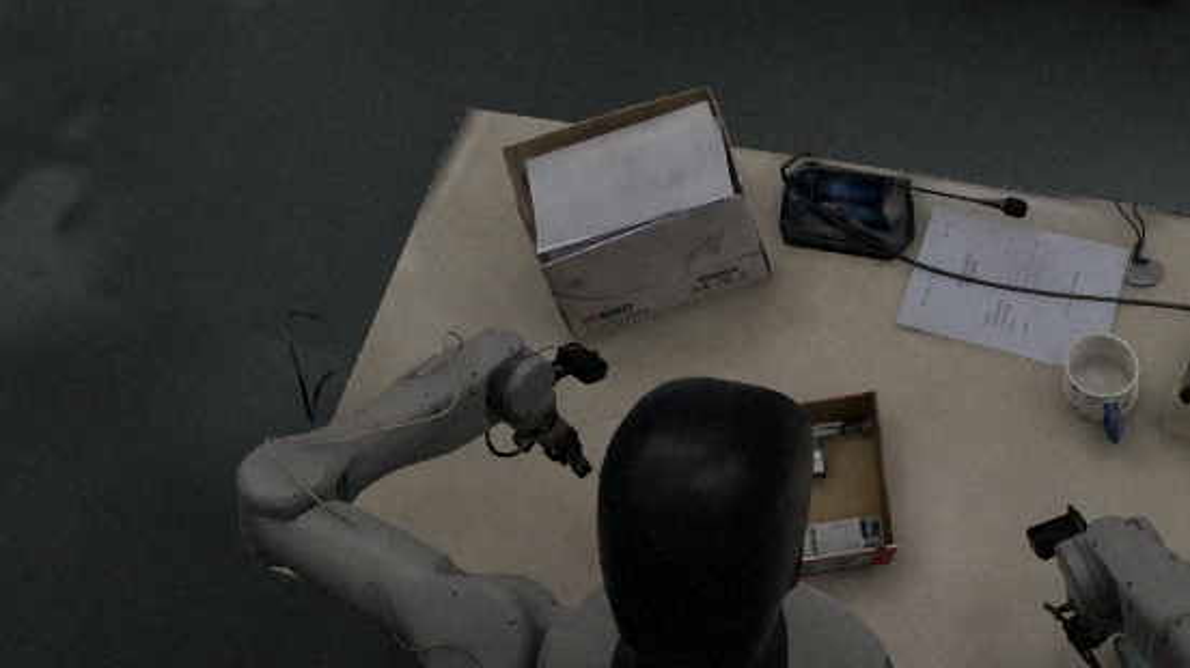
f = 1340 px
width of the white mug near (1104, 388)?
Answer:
0.10 m.
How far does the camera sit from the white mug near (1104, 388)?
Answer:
1.88 m.
